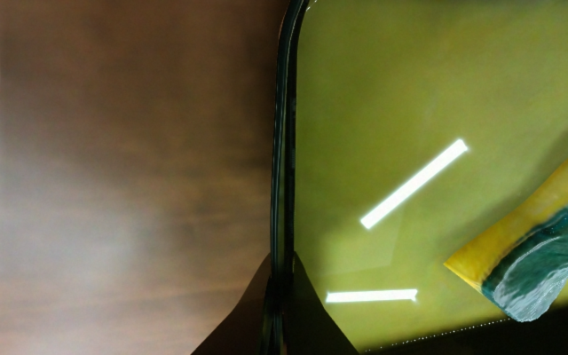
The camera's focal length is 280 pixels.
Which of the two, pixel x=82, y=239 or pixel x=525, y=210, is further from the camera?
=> pixel x=525, y=210
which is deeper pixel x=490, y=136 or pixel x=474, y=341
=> pixel x=474, y=341
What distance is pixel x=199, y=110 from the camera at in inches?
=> 3
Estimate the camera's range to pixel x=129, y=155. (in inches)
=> 4
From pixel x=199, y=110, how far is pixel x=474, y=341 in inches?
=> 8
